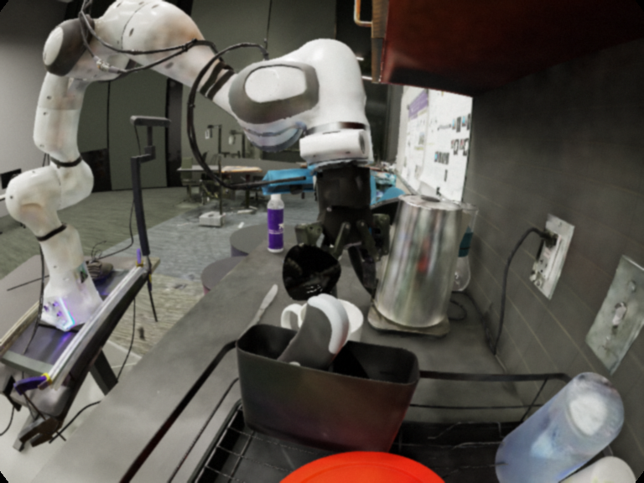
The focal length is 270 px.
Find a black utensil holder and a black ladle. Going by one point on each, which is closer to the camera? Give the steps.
Black utensil holder: pixel (350, 407), depth ≈ 19.1 cm
Black ladle: pixel (309, 278), depth ≈ 26.8 cm
Comparison: 19.1 < 26.8
Closer: black utensil holder
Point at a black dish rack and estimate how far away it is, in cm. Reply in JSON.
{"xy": [567, 380], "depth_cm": 19.1}
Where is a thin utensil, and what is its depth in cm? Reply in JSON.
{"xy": [264, 304], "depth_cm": 53.6}
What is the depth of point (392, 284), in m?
0.462
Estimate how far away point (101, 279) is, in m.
0.692
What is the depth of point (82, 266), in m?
0.488
